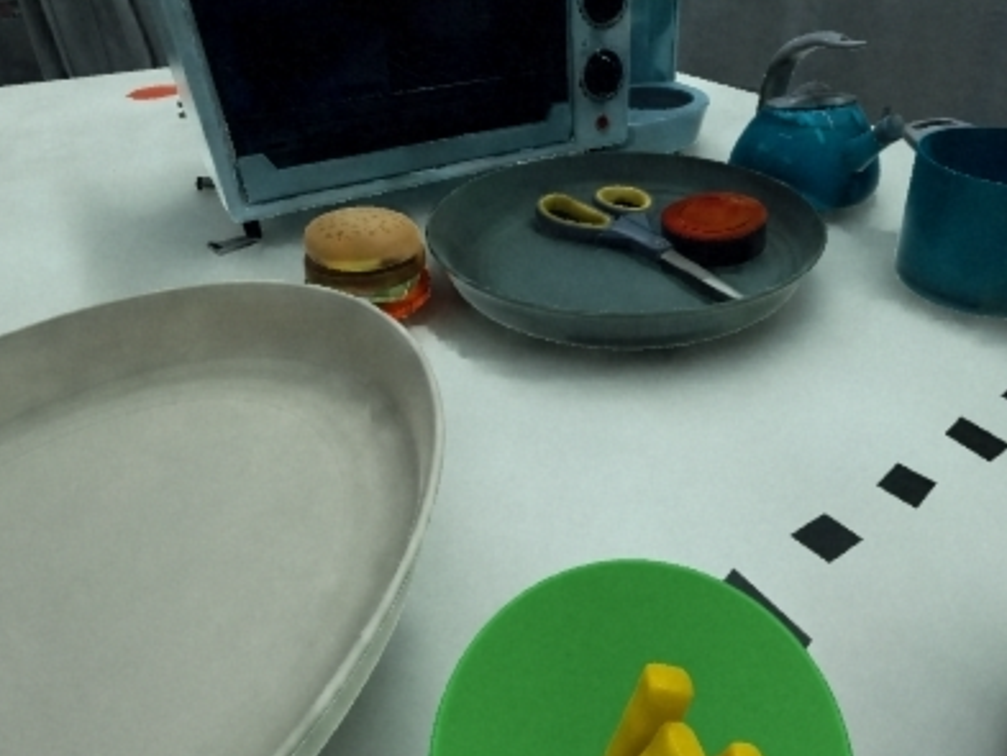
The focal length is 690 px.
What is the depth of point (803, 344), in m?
0.382
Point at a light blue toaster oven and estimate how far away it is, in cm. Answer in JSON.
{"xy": [357, 98], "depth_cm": 46.2}
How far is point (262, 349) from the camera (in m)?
0.291
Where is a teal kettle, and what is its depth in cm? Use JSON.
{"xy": [841, 139], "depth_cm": 50.8}
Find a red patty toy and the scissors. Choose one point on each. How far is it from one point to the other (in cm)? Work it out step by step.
Red patty toy: at (700, 224), depth ~ 45.4 cm
Scissors: at (629, 234), depth ~ 46.4 cm
Difference across the image ~ 4.7 cm
Depth difference = 46.4 - 45.4 = 1.0 cm
Straight-line distance = sqrt(difference across the image**2 + depth difference**2) = sqrt(4.7**2 + 1.0**2) = 4.8 cm
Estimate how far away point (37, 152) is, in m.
0.672
